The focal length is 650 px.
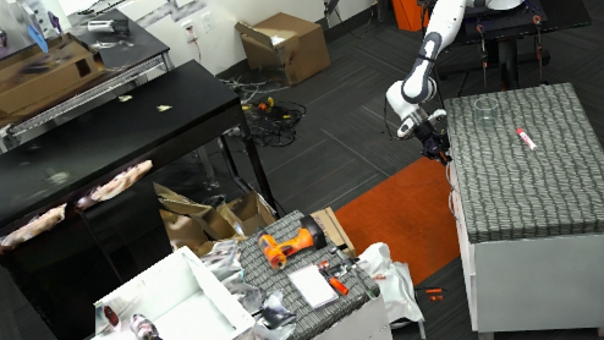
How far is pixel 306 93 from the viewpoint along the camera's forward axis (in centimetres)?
399.5

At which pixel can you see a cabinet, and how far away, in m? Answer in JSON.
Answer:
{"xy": [334, 329], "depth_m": 1.943}

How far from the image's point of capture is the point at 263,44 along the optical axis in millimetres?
4022

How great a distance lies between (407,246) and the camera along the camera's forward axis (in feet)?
9.27

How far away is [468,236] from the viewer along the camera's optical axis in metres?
2.04

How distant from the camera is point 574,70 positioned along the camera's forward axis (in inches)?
139.66

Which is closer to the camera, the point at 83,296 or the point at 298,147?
the point at 83,296

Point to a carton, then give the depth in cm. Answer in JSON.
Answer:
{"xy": [289, 53], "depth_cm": 397.1}

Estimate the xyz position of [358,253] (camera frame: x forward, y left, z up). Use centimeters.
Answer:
(285.8, -24.9, -36.8)

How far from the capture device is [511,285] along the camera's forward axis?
2.17 meters

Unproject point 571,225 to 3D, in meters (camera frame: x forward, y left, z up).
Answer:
(1.978, -0.809, -0.167)

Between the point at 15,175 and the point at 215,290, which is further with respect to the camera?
the point at 15,175

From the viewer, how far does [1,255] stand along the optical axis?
2453mm

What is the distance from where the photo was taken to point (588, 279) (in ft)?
6.95

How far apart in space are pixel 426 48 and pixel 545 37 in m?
1.88

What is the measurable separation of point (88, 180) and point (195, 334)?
0.87m

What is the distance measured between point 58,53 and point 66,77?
0.928ft

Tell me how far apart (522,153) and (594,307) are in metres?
0.56

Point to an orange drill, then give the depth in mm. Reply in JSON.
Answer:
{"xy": [312, 230], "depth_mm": 2101}

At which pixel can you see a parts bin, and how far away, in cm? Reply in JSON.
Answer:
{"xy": [143, 325], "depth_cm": 178.0}

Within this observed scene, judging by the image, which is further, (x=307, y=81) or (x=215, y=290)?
(x=307, y=81)
